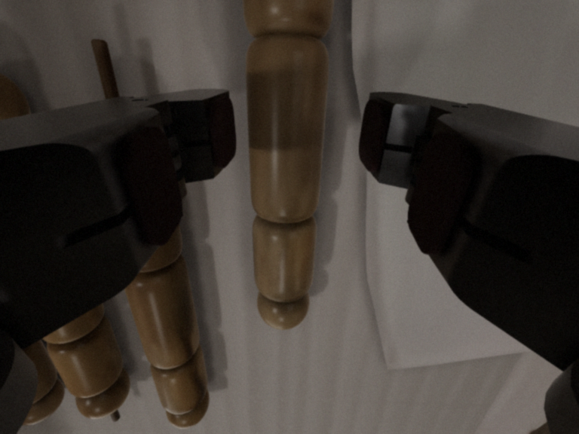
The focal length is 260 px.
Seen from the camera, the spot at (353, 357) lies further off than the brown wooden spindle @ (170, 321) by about 3.0 inches.
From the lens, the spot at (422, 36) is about 6.0 inches away.
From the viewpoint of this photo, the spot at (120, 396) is 10.7 inches away.
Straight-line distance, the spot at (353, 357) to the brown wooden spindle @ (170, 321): 7.8 inches.
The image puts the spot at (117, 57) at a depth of 6.7 inches.
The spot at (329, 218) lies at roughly 8.5 inches from the camera.
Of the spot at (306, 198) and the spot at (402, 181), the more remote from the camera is the spot at (306, 198).
